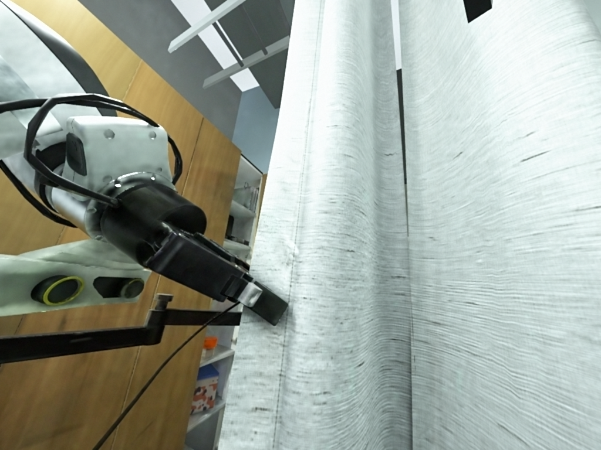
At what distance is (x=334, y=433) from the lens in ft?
0.482

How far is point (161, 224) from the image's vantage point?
0.159 meters

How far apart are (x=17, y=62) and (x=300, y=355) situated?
0.951 feet

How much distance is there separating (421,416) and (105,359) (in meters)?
1.001

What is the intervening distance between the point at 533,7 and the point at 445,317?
322 mm

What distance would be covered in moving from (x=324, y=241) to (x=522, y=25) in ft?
0.937

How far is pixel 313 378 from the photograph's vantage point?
0.151m

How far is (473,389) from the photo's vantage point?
0.182 metres

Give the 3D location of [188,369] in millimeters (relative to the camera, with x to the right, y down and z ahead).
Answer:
(-563, 725, 960)

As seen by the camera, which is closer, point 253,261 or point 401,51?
point 253,261

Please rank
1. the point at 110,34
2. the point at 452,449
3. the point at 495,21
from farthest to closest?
the point at 110,34, the point at 495,21, the point at 452,449

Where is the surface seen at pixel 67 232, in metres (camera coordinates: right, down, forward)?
(-0.759, 0.024, 0.625)

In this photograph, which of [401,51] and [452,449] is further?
[401,51]

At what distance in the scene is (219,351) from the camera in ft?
4.118

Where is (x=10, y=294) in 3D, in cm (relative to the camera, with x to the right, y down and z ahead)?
(-19.8, 4.7, 13.1)

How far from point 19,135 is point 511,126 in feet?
1.346

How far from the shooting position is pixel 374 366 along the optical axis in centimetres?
21.0

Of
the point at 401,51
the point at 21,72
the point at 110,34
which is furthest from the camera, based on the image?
the point at 110,34

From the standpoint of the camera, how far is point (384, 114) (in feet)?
1.081

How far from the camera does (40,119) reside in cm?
10.4

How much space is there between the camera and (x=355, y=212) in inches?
7.79

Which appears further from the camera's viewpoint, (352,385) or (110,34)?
(110,34)

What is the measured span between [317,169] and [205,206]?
41.85 inches
